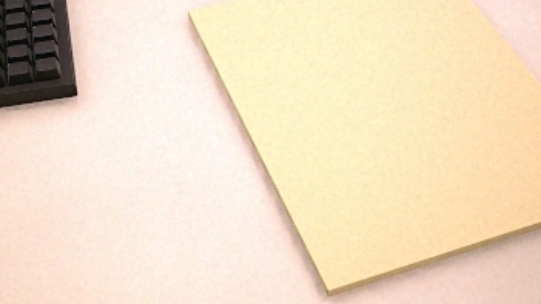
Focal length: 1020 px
Query: Give me the difference in range between the spot at pixel 159,19 and the spot at pixel 275,148, the first being farther. (Unit: meters) Digits only.
Result: 0.108
Query: Estimate the distance that separates the spot at pixel 113,303 and the spot at pixel 464,19. (Unit: meters) Digits only.
Result: 0.347
Query: I'd like to know the distance between the spot at pixel 159,19 and the spot at pixel 25,70. (Unit: meters) Digits only.
Result: 0.119
Query: What's the depth to the spot at pixel 464,19 in meters? Digits only.
Result: 0.767
Query: How far back from the lens is the spot at pixel 216,84 in meters? Digits only.
Result: 0.731
